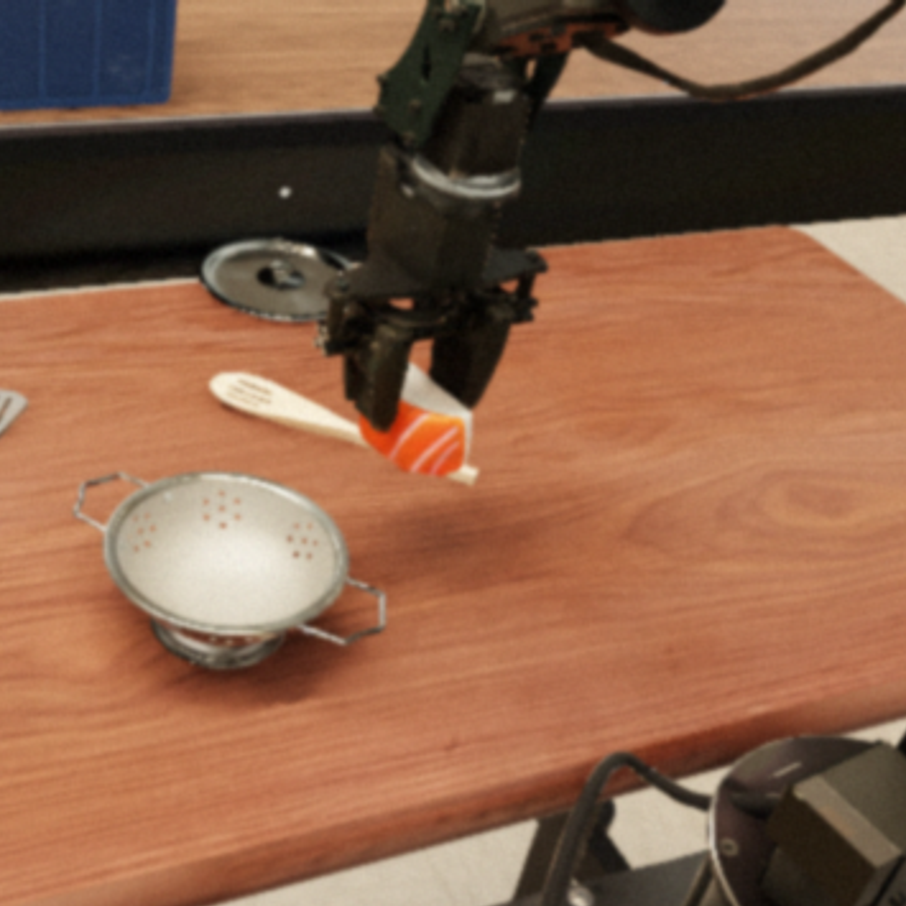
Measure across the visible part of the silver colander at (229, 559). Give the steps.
Actual span ≈ 8.4 cm
Opposite edges: (229, 472), (229, 668)
Span in pixels = 668 - 472 = 196 px
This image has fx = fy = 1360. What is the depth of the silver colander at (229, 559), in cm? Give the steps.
Distance = focal length * actual span / span in pixels = 1360 * 8.4 / 196 = 58.3 cm
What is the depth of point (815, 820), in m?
0.342
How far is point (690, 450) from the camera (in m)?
0.700
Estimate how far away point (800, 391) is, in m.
0.761
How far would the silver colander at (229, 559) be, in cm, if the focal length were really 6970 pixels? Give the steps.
Distance = focal length * actual span / span in pixels = 6970 * 8.4 / 196 = 298.7 cm
